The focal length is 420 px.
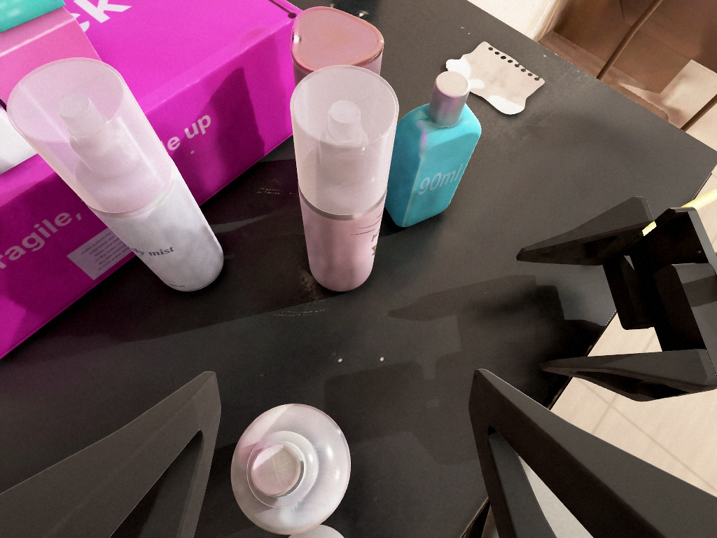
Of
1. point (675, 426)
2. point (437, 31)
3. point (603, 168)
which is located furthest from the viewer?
point (675, 426)

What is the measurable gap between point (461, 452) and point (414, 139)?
0.711 feet

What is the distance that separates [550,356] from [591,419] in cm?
94.7

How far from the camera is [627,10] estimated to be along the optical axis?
140.6cm

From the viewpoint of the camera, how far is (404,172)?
0.971 ft

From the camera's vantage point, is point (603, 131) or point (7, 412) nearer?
point (7, 412)

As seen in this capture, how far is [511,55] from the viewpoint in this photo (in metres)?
0.46

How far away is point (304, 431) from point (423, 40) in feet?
1.44

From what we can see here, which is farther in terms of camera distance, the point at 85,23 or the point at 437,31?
the point at 437,31

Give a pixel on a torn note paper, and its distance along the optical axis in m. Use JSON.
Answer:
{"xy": [484, 79], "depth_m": 0.441}

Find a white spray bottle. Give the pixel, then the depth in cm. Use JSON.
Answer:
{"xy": [170, 223], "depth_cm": 25.0}

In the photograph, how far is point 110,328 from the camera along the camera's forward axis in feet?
1.05

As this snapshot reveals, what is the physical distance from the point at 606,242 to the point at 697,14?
4.979 ft

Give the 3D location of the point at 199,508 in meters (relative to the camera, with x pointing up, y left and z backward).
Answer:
(-0.056, 0.037, -0.099)

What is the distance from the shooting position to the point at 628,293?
0.955 ft

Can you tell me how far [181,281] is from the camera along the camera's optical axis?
0.31 m

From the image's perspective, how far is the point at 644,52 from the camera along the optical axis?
4.977ft

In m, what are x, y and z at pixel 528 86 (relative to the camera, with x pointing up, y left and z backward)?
(0.190, -0.178, -0.440)

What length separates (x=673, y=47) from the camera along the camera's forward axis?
4.580 feet
